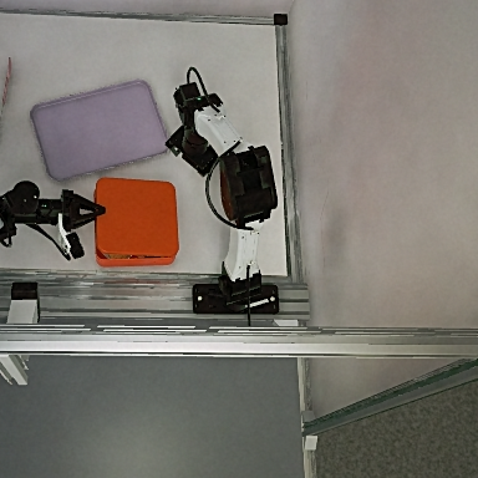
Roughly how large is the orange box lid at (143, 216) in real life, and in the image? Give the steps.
Physical size: about 18.9 cm
Opposite edges: (96, 216), (176, 216)
Size in pixels = 176 - 96 = 80 px
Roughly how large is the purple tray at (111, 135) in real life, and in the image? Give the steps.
Physical size: about 31.6 cm
Opposite edges: (38, 145), (160, 113)
Size in pixels = sqrt((160 - 38)^2 + (145 - 113)^2) = 126 px
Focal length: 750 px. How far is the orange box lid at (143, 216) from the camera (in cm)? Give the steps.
Depth = focal length * physical size / size in pixels = 750 * 18.9 / 80 = 177.2 cm
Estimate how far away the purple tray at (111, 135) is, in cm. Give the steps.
Depth = focal length * physical size / size in pixels = 750 * 31.6 / 126 = 188.1 cm
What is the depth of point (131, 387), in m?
1.688
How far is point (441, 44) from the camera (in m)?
1.068
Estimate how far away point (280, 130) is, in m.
1.954
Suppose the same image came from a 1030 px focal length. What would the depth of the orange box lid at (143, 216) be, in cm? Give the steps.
Depth = focal length * physical size / size in pixels = 1030 * 18.9 / 80 = 243.3 cm
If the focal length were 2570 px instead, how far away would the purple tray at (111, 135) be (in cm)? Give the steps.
Depth = focal length * physical size / size in pixels = 2570 * 31.6 / 126 = 644.5 cm
